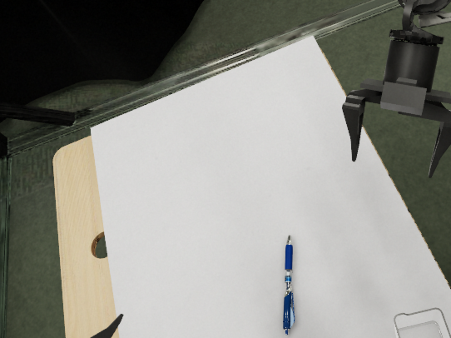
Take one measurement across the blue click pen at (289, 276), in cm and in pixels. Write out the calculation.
Real span ≈ 14.0 cm
Edge pixels: (289, 234), (289, 329)
Apparent span = 329 - 234 = 95 px
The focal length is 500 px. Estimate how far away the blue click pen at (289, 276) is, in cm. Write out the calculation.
Depth = focal length * real span / apparent span = 500 * 14.0 / 95 = 73.7 cm
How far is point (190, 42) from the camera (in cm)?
201.5
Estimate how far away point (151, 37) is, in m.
1.827
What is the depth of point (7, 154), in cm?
187.7
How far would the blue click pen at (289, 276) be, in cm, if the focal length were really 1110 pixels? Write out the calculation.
Depth = focal length * real span / apparent span = 1110 * 14.0 / 95 = 163.6 cm
